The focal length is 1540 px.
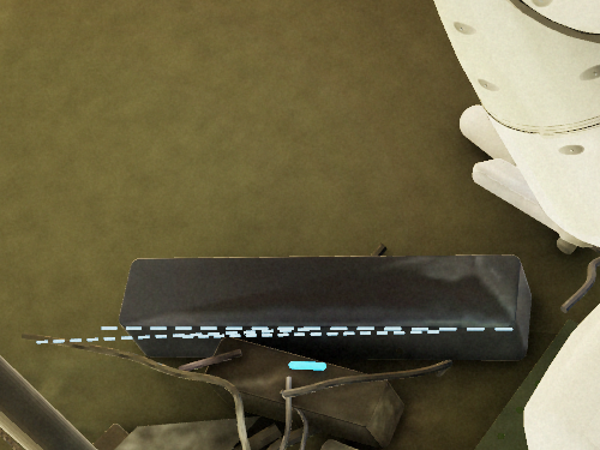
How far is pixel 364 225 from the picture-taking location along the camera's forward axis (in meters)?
1.33

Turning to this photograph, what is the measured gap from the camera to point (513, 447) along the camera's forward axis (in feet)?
3.84

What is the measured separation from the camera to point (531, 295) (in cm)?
123.9

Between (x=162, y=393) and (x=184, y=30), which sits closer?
(x=162, y=393)

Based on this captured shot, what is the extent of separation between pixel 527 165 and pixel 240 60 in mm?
825

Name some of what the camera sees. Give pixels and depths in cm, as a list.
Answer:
- long dark rectangular block (340, 324): 121.2 cm

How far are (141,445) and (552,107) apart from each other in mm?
706

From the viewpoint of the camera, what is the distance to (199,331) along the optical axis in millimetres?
1258

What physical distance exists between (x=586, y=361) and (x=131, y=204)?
2.442ft

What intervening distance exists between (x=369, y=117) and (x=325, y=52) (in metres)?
0.09

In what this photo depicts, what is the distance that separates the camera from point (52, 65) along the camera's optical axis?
5.017 feet

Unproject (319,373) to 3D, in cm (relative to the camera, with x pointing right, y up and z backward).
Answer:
(1.6, -11.7, -120.9)

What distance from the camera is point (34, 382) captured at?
4.400ft

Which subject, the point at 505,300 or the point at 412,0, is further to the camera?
the point at 412,0

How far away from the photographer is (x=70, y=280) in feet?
4.55

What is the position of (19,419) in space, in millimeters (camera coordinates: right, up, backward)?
(-126, -88, -699)

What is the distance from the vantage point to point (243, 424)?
1.20 metres

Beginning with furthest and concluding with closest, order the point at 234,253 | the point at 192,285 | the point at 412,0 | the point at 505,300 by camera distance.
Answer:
the point at 412,0 > the point at 234,253 > the point at 192,285 > the point at 505,300
